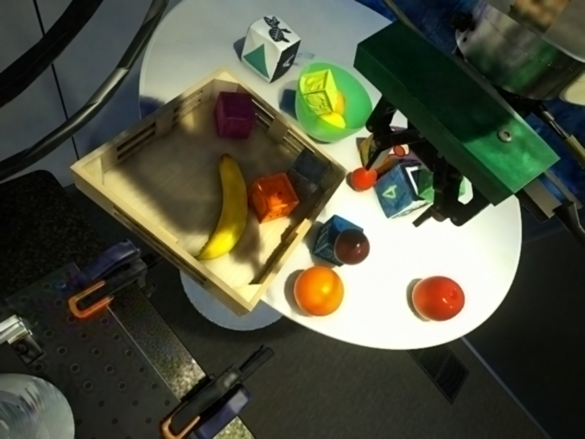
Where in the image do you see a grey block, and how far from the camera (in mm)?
[306, 178], 526 mm

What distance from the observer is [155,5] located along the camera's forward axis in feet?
0.396

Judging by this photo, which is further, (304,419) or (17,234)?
(304,419)

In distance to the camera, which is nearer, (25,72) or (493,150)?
(25,72)

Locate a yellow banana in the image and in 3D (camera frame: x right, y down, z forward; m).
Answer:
(238, 191), at (-0.080, -0.041, 0.486)

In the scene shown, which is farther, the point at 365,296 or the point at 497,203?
the point at 365,296

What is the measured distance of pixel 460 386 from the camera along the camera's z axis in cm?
181.4

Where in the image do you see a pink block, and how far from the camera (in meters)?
[232, 116], 0.519 meters

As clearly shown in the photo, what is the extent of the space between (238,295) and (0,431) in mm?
238

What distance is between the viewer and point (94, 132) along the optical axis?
1296 mm

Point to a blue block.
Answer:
[401, 178]

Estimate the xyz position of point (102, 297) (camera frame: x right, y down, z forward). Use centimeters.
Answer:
(-23.6, 9.7, 41.1)

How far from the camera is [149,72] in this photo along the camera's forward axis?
1.836ft

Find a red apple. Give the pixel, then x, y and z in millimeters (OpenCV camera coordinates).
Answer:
(441, 293), at (238, 118, 529)

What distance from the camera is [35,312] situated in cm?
39.1

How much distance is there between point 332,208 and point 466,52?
0.388 m

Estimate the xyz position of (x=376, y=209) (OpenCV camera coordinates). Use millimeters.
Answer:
(162, -20, 638)

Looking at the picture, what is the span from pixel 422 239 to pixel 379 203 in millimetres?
111

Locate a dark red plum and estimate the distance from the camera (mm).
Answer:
[352, 245], 459 mm

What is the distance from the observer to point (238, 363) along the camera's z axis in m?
1.427

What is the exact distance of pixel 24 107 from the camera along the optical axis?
100.0 cm

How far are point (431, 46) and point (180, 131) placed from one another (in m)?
0.422

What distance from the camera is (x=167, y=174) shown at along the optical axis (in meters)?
0.495
